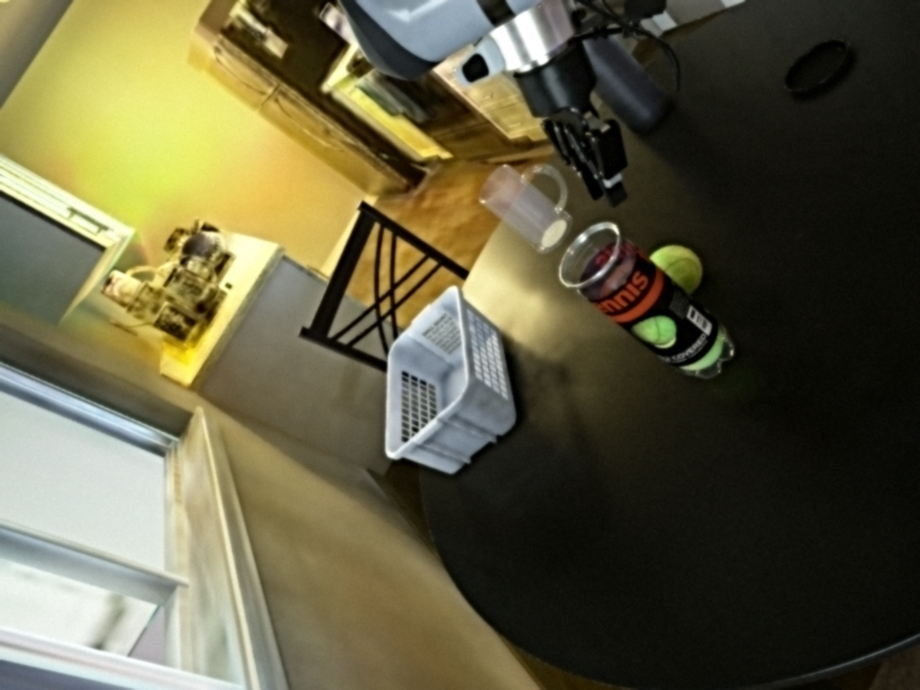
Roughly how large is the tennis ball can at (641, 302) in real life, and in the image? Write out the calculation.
Real span ≈ 21.8 cm
Opposite edges: (575, 240), (717, 373)
Span in pixels = sqrt((717 - 575)^2 + (373 - 240)^2) = 195 px
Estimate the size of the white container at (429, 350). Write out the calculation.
Real span ≈ 31.8 cm
Opposite edges: (449, 473), (455, 285)
Span in pixels = sqrt((455 - 449)^2 + (473 - 285)^2) = 188 px
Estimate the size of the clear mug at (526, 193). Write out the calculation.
Real span ≈ 16.7 cm
Opposite edges: (497, 168), (570, 230)
Span in pixels = sqrt((570 - 497)^2 + (230 - 168)^2) = 96 px
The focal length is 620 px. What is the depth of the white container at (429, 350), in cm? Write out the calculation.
Distance = focal length * real span / span in pixels = 620 * 31.8 / 188 = 104.9 cm
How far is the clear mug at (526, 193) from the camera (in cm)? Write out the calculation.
Distance = focal length * real span / span in pixels = 620 * 16.7 / 96 = 107.9 cm
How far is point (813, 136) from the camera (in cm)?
76.0
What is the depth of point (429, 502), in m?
1.008
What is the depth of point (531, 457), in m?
0.869
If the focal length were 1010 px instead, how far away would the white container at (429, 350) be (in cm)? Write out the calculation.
Distance = focal length * real span / span in pixels = 1010 * 31.8 / 188 = 170.8 cm
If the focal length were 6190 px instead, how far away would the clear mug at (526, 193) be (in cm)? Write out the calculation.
Distance = focal length * real span / span in pixels = 6190 * 16.7 / 96 = 1076.8 cm
